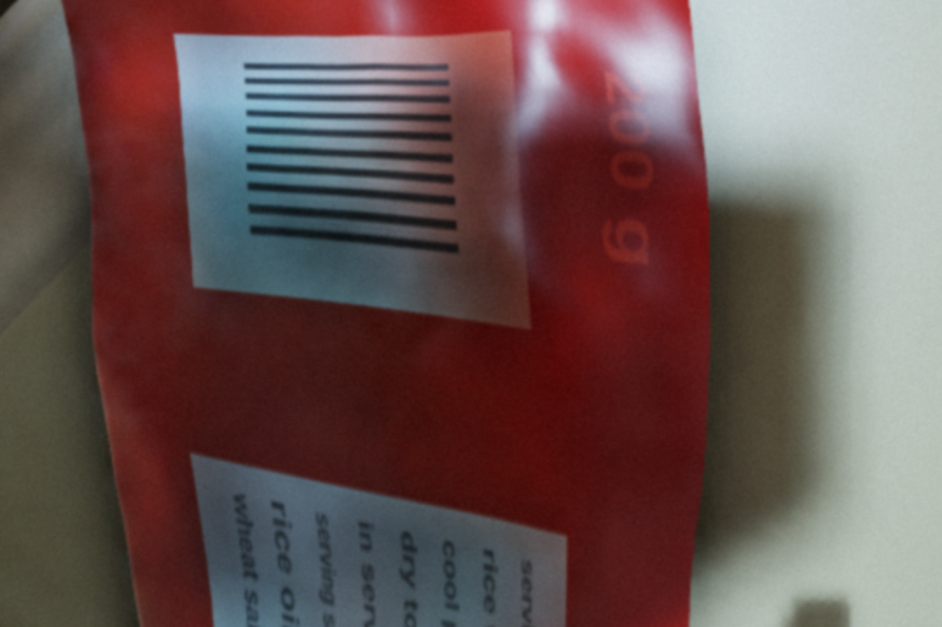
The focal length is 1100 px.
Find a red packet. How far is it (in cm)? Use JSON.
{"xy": [486, 496], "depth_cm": 11.3}
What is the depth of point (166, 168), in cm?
11.8
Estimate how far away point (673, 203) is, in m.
0.112
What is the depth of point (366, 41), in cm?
11.2
